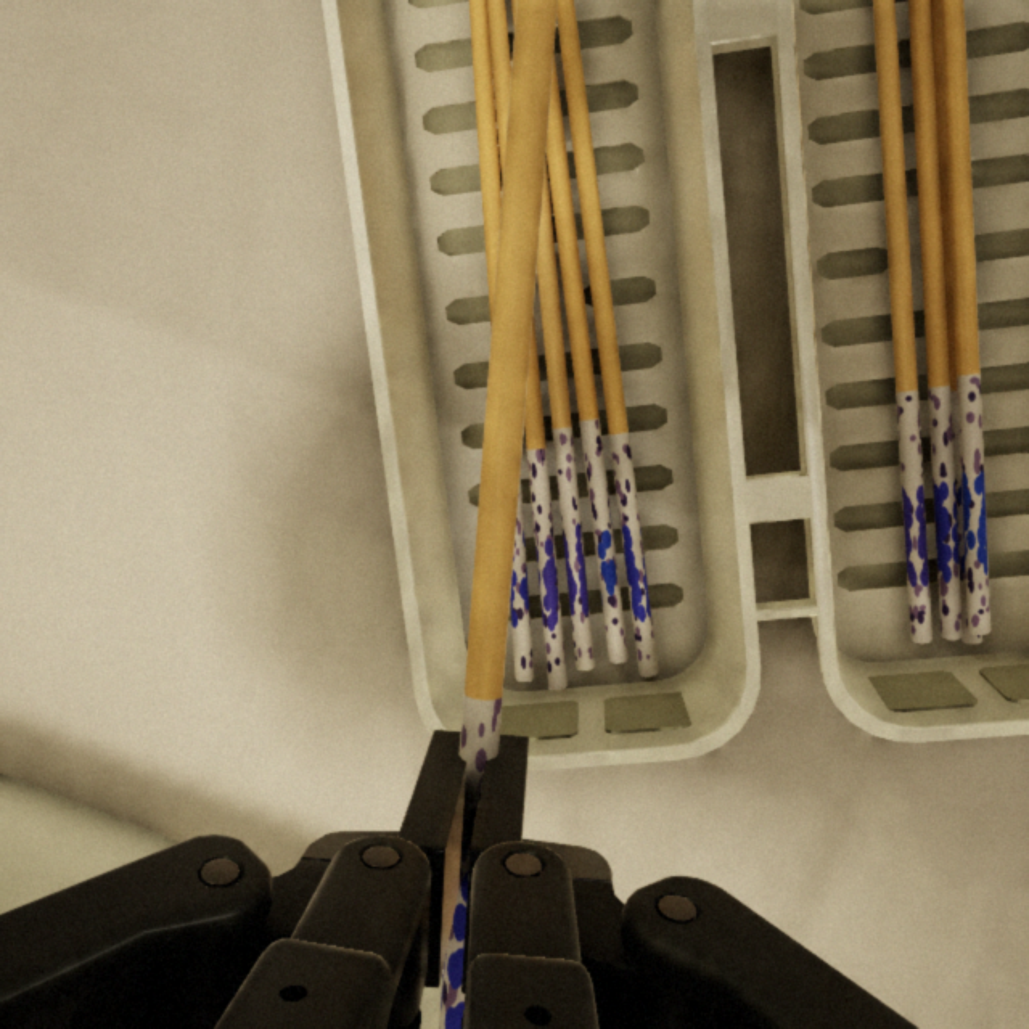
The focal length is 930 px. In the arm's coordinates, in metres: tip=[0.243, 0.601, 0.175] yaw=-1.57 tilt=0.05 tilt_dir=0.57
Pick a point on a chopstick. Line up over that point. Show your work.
Chopstick: at (645, 631)
Going straight down, the gripper lands at: (532, 592)
Error right in the image ≈ 0.037 m
Error up in the image ≈ -0.007 m
Image right, in the arm's axes = (cos(yaw), sin(yaw)) = (cos(-1.57), sin(-1.57)) = (0.001, -1.000)
Image up, in the arm's axes = (-sin(yaw), cos(yaw)) = (1.000, 0.001)
Move = error right × image right + error up × image up = 0.037 × (0.001, -1.000) + (-0.007) × (1.000, 0.001) = (-0.007, -0.037) m
Target = tip + move = (0.243, 0.601) + (-0.007, -0.037) = (0.236, 0.564) m
Distance to move = √((-0.007)² + (-0.037)²) = 0.038 m
Already lined up (within 0.02 m)? 0.038 ≥ 0.02, so no
